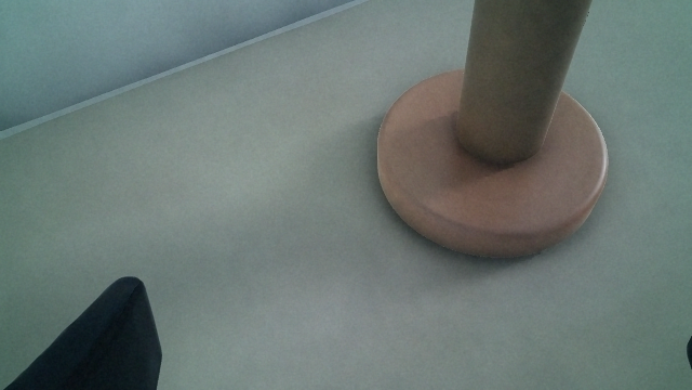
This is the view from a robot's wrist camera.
* **estimated depth of pixel (x=208, y=285):** 29.0 centimeters
* **camera-to-wooden paper towel holder @ (x=550, y=194) distance:** 28.7 centimeters
* **viewer distance to the brown cardboard tube @ (x=495, y=86):** 25.9 centimeters
* **camera proximity pixel (x=294, y=112) vs pixel (x=475, y=254):** Pixel (x=475, y=254)
* **range to pixel (x=422, y=345):** 26.5 centimeters
* **pixel (x=231, y=105) camera depth:** 37.0 centimeters
* **farther from camera (pixel (x=431, y=21) vs pixel (x=40, y=75)):** Pixel (x=431, y=21)
